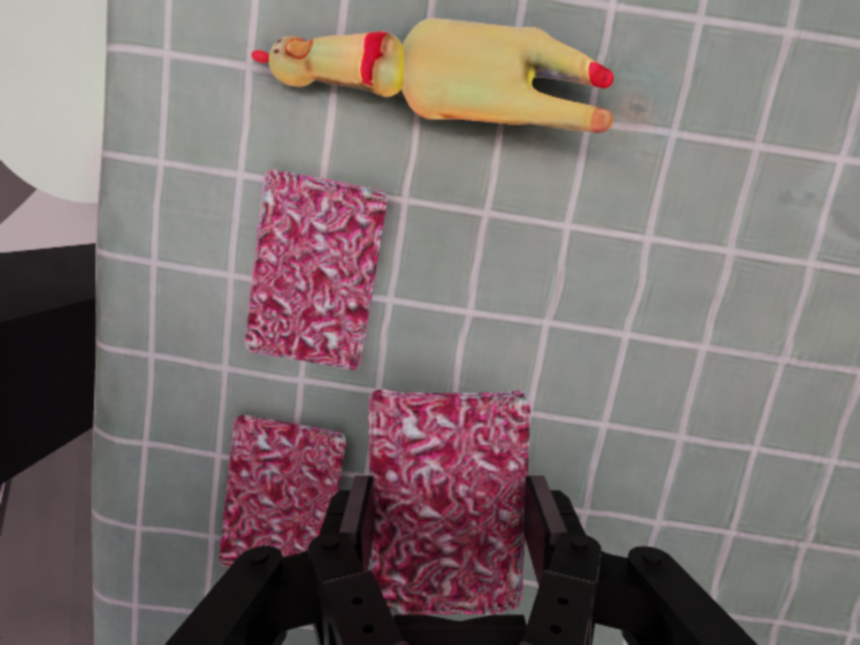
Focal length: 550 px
What is the vertical displacement of the pink patterned rectangle at column 320, row 293 from the gripper axis in the tool frame? Give it in metres. A rough figure will do. Digits only. Positive means up.
Answer: 0.06
Going 0.11 m along the direction the fingers point: short of the surface at column 817, row 102 still? Reply YES or NO.
Answer: NO.
How does the arm need to move the fingertips, in the gripper frame, to reach the yellow rubber chicken? Give it in metres. A rough figure will do. Digits only. Count right and up and forward as positive.
Answer: [-0.01, 0.15, 0.06]
From the tips of the fingers, how far forward along the approach axis is the pink patterned rectangle at column 320, row 293? Give it in metres. A rough figure will do. Digits only.
Answer: 0.08
Relative to the gripper's current aim, how far over and up or down is the surface at column 817, row 102? Give it in metres. A rough figure will do. Digits only. Positive means right and up.
Answer: [0.16, 0.15]
Tell me which way, left or right, the TCP should go for the pink patterned rectangle at column 320, row 293.
Answer: left
Tell the distance of the fingers tips to the surface at column 481, row 59. Give it in metres. A rough figure will do. Digits only.
Answer: 0.17
